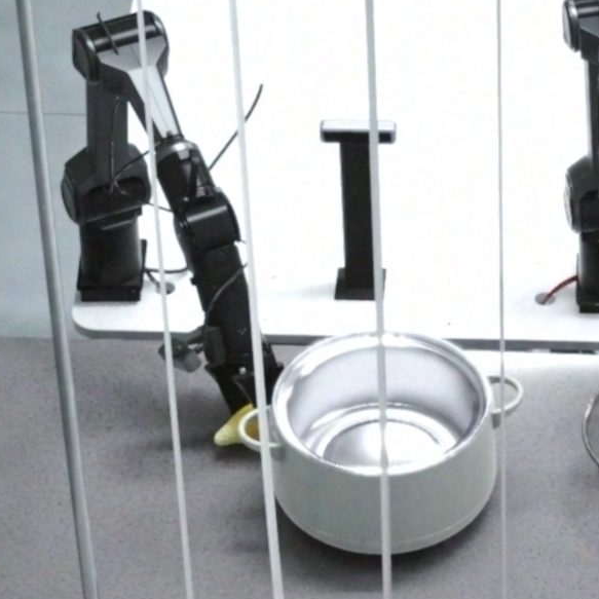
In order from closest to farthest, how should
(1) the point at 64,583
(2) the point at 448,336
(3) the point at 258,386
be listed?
(3) the point at 258,386, (1) the point at 64,583, (2) the point at 448,336

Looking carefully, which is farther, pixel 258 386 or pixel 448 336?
pixel 448 336

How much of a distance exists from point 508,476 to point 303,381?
0.252 m

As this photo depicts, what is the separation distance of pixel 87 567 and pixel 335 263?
3.341 feet

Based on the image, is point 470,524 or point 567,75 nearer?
point 470,524

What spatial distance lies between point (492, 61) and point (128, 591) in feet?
3.779

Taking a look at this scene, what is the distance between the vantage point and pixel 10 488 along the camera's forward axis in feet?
14.920

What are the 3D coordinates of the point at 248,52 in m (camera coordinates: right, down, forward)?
(-0.066, -0.317, 5.321)

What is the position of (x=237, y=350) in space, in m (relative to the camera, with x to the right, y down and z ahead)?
(-0.068, 0.056, 4.532)

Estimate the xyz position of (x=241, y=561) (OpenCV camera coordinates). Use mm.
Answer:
(-62, 282, 4442)

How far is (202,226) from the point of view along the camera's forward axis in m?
4.495

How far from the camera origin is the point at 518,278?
4.946 m

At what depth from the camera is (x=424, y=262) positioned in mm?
4978

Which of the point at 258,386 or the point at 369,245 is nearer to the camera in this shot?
the point at 258,386

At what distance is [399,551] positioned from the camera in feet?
14.469

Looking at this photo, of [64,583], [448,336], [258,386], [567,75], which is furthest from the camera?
[567,75]

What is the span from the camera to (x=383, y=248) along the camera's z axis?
5.002m

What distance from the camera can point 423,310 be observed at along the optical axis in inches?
193.21

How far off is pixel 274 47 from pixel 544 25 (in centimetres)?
35.0

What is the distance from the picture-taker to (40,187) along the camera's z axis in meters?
3.732

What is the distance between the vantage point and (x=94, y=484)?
14.918ft

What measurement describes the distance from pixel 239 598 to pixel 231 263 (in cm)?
37.7

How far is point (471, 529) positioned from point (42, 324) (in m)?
1.750
